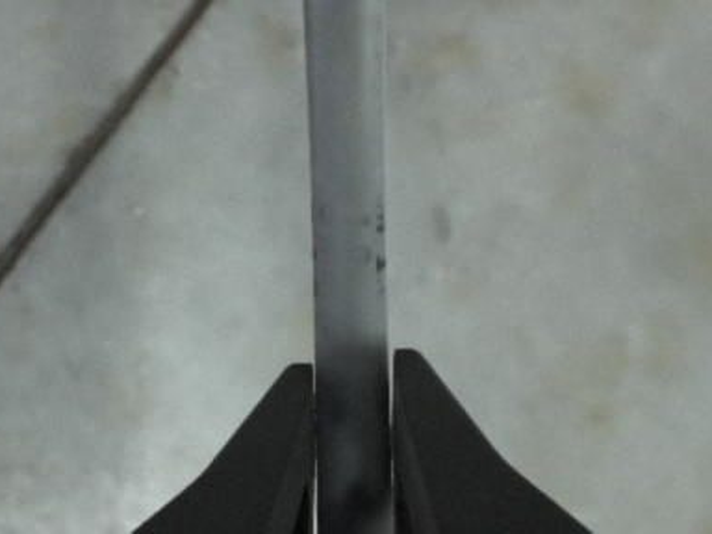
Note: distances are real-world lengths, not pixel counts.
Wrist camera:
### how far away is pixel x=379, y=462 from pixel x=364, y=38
5.2 cm.

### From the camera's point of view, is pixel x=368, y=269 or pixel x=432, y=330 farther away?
Pixel x=432, y=330.

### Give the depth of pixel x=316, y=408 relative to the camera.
11.0 cm.

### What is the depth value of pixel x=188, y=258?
20.1 cm.

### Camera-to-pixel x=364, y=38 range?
10.5 cm.

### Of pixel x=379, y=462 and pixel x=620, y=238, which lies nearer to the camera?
Pixel x=379, y=462.

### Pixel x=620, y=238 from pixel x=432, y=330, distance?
4.8 cm.

